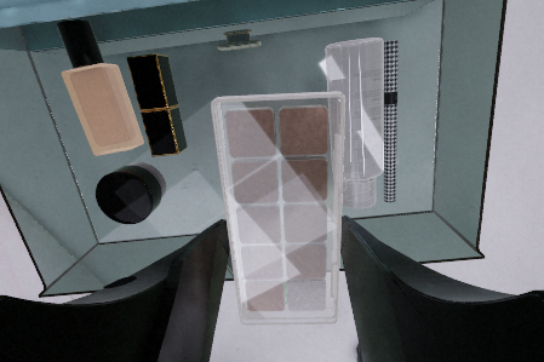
| jaw tip to the tan foundation bottle located at (107, 120) distance (cm) | 16.7 |
